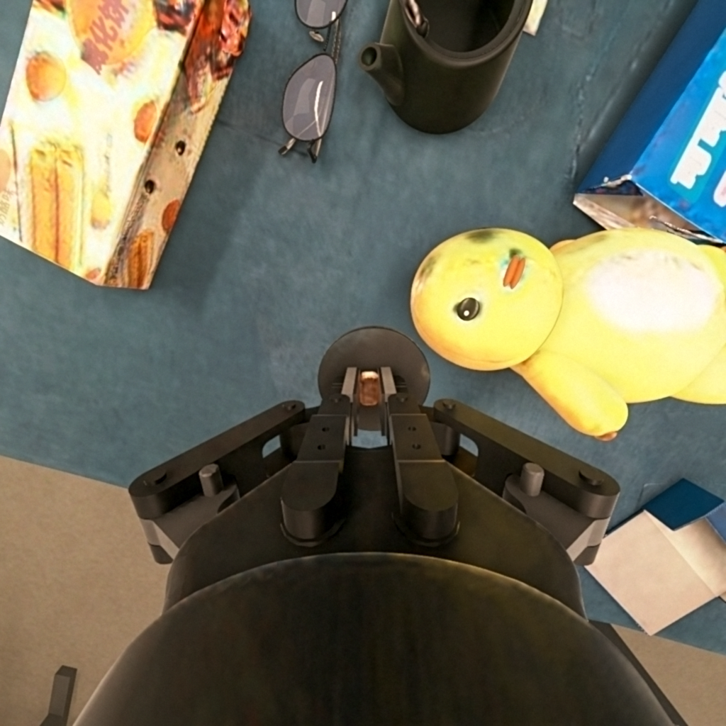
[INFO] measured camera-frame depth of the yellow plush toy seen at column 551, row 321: 0.166 m
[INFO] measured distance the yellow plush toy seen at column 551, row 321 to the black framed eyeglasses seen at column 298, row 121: 0.229 m
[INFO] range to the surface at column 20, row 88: 0.176 m
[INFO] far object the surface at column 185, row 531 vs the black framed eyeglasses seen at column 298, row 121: The black framed eyeglasses seen at column 298, row 121
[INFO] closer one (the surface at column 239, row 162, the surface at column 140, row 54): The surface at column 140, row 54
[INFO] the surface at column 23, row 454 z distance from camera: 0.286 m
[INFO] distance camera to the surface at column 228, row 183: 0.233 m
